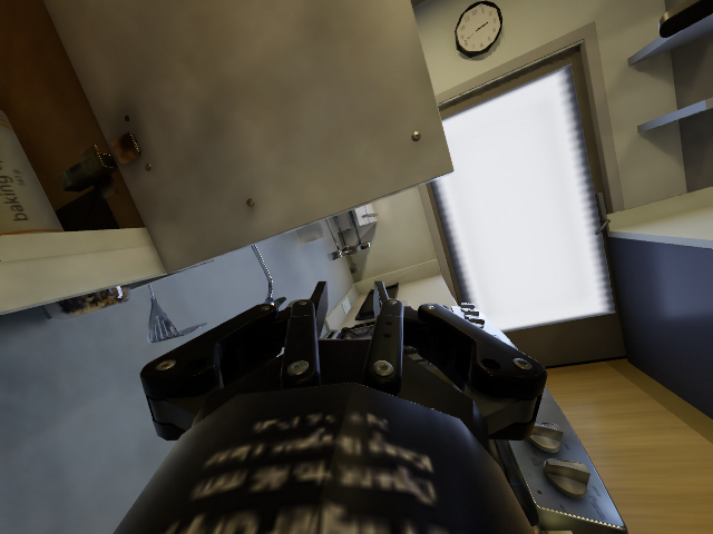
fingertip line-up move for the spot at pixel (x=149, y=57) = 17.9 cm left; 18.8 cm up
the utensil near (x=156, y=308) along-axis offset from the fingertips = 20.9 cm
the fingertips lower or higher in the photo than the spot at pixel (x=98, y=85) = lower
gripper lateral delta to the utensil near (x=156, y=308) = 33.9 cm left
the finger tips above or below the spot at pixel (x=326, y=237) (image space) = below
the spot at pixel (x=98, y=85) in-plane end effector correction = 23.8 cm left; 17.0 cm up
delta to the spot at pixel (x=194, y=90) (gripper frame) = 13.9 cm left; 16.0 cm up; 8.3 cm forward
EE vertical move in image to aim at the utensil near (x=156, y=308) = down
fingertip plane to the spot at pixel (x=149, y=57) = 9.1 cm
